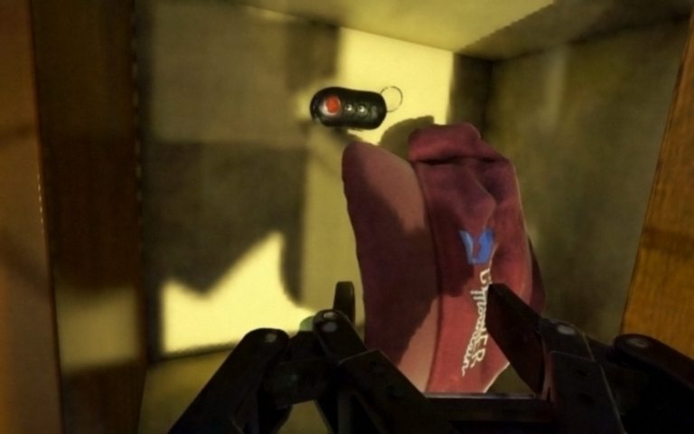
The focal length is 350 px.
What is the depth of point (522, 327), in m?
0.126
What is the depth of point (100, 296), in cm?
12.4
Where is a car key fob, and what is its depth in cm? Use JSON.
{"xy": [370, 108], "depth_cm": 29.6}
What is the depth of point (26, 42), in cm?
6.9
